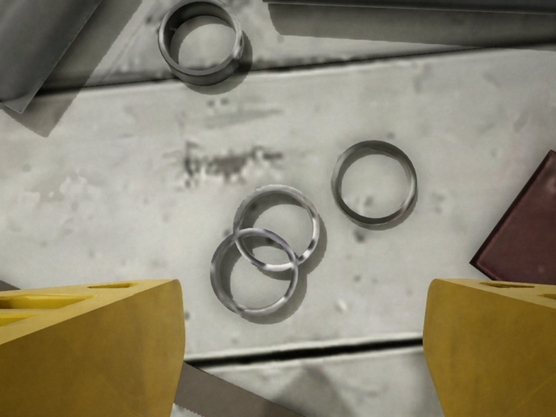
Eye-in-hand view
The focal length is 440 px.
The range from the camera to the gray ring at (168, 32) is sixteen centimetres.
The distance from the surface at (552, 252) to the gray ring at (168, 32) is fifteen centimetres.
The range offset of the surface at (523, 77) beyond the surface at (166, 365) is nine centimetres.
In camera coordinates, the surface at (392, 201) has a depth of fifteen centimetres.
